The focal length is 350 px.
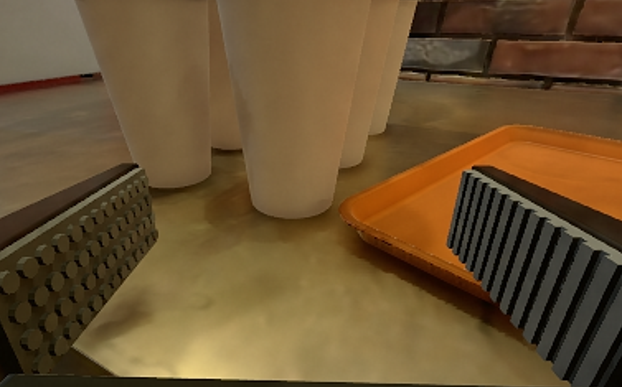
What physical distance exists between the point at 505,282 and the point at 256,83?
0.522 feet

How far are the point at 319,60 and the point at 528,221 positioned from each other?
0.475 ft

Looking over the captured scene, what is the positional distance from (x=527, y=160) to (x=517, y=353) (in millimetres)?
252

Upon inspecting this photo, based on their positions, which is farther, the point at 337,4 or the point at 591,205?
the point at 591,205

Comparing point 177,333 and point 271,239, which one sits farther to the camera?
point 271,239

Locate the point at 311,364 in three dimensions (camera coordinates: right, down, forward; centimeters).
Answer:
(-0.1, 6.7, 12.8)

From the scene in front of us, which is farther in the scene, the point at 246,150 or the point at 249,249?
the point at 246,150

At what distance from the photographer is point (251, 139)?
21.4 centimetres

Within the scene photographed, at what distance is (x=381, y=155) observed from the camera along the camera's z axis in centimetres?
35.5

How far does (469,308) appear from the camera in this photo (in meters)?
0.162

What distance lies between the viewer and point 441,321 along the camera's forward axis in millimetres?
153

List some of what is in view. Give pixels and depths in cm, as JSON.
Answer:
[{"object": "white cup", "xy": [274, 94], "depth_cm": 19.3}]

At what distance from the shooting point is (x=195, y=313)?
0.490 ft

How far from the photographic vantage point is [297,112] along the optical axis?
0.198m

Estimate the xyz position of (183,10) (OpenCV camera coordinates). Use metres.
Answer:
(-0.081, -0.112, 0.227)

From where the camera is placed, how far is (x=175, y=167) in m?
0.264

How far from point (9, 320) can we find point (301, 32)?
0.552 ft

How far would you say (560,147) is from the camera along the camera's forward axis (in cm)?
37.6
